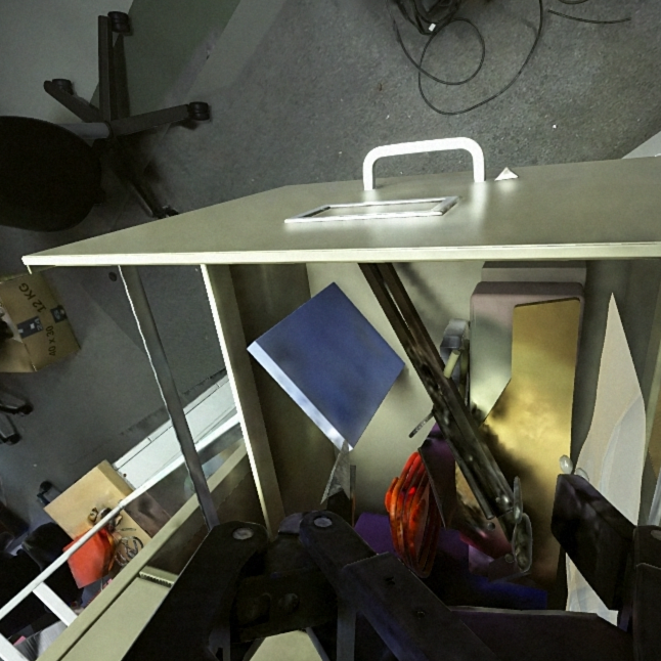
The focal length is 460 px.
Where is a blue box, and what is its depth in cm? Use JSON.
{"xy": [311, 352], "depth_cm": 43.0}
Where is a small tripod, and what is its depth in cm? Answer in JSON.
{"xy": [414, 332], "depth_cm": 41.7}
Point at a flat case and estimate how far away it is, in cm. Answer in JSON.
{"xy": [483, 302], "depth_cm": 36.0}
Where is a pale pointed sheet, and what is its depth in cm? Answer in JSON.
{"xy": [614, 436], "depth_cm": 27.1}
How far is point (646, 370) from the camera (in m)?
0.301
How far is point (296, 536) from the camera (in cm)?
11.6
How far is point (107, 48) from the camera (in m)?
1.499
